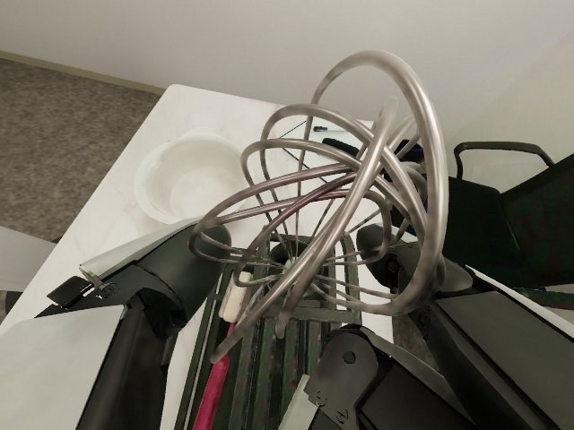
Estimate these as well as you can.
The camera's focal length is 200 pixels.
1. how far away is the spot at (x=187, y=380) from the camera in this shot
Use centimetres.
27
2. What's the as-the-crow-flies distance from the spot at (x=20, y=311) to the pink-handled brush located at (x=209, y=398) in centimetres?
40
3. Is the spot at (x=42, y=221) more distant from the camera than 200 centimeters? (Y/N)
N
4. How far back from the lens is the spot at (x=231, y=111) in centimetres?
64
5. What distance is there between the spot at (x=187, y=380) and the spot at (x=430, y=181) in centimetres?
38
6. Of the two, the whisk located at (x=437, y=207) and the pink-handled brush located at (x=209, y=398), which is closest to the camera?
whisk
